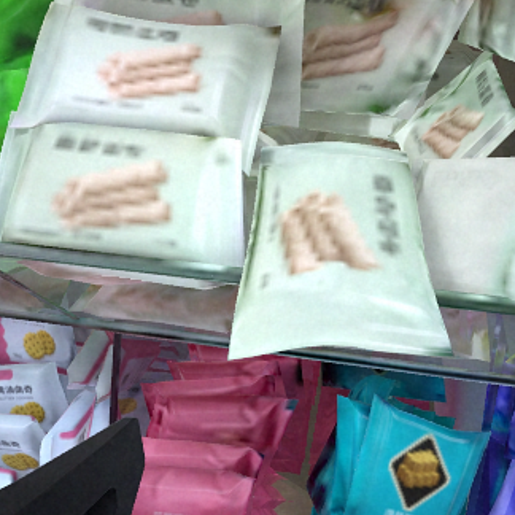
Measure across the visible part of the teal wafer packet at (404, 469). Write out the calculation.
Real size ≈ 5.9 cm
Edges: (357, 458), (470, 486)
Apparent size = √((470 − 357)² + (486 − 458)²) = 116 px
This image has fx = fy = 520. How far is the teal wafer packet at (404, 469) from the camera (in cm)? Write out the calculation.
Depth = focal length × real size ÷ apparent size = 520 × 5.9 ÷ 116 = 26.4 cm
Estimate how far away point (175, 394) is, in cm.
30.8
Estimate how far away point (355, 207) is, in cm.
16.9
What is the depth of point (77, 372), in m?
0.30
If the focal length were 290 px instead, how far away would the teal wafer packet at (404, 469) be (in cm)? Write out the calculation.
Depth = focal length × real size ÷ apparent size = 290 × 5.9 ÷ 116 = 14.8 cm
